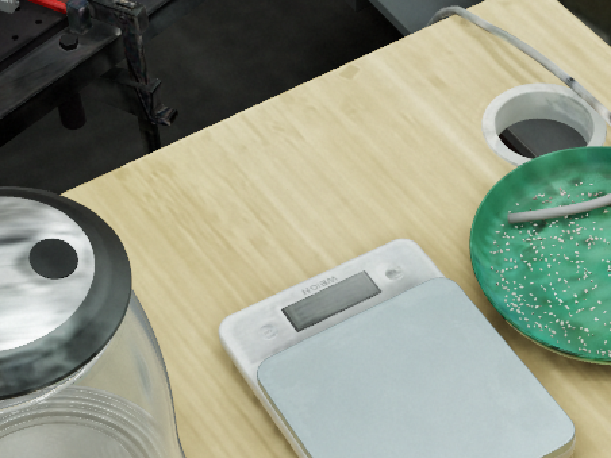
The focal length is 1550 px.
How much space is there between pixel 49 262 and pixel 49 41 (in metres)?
0.589

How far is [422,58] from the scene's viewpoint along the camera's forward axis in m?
1.190

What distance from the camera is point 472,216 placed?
3.540 ft

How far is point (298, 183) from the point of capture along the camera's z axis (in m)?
1.108

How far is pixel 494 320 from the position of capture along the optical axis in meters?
1.016

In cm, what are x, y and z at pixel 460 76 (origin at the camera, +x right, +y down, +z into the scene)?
(11.7, -11.6, 117.5)

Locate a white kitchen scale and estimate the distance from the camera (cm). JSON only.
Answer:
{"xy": [429, 383], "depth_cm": 95.4}

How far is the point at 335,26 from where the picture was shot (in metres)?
2.342

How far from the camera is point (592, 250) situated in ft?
3.444

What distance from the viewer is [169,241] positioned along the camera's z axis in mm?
1076

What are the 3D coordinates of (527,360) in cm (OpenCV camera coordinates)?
(14.4, 8.5, 99.4)

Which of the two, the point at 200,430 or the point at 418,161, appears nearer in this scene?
the point at 200,430

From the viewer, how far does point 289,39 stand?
232.6 centimetres

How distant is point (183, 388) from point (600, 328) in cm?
27.3

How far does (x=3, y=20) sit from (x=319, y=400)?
19.14 inches

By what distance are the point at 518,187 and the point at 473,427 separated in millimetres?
219

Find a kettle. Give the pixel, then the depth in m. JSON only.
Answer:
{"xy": [27, 389], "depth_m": 0.679}
